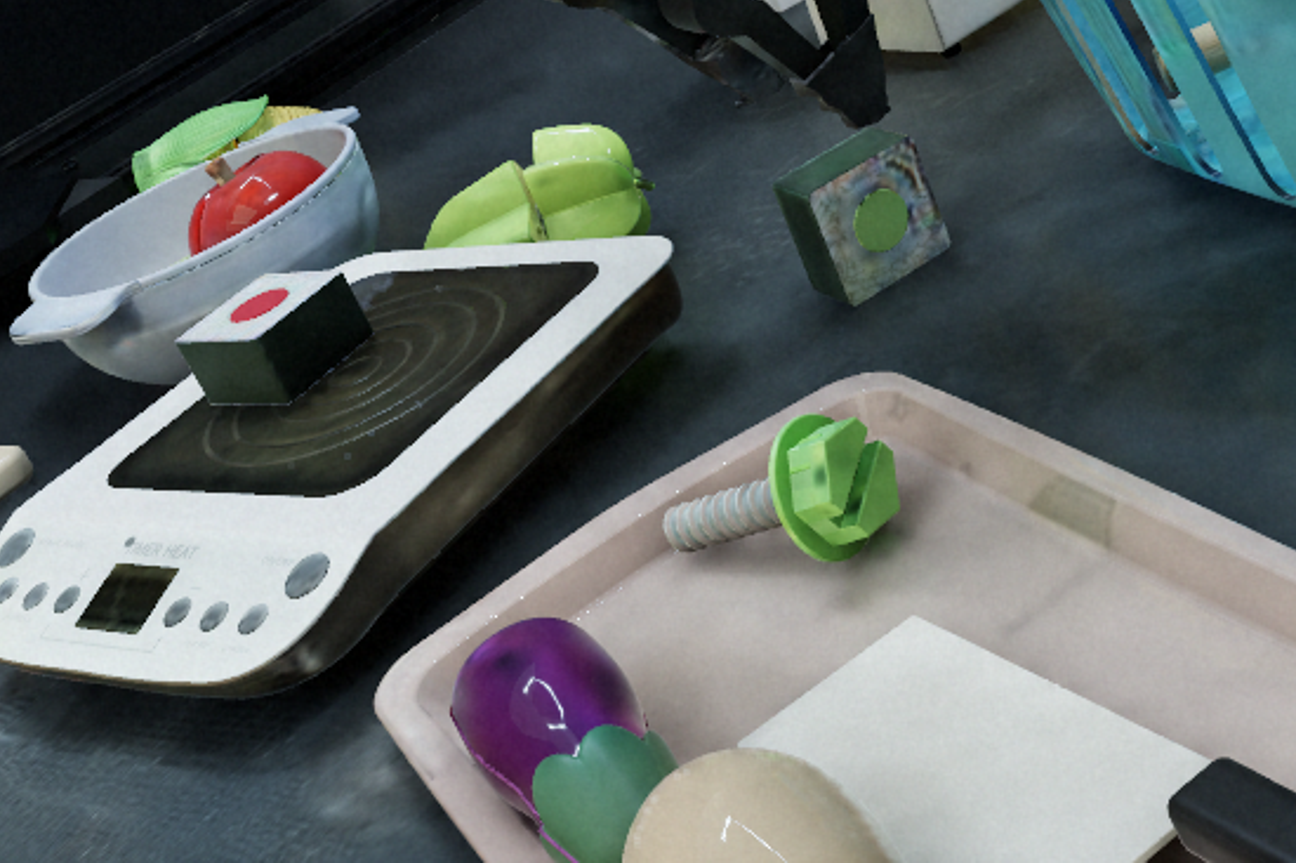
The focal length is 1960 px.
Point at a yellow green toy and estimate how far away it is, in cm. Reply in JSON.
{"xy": [566, 178], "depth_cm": 62.2}
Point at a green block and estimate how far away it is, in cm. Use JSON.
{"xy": [863, 196], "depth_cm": 55.5}
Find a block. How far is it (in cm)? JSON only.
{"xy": [319, 307], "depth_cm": 55.8}
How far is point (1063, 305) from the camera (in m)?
0.518
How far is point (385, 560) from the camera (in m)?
0.470
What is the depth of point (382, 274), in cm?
62.0
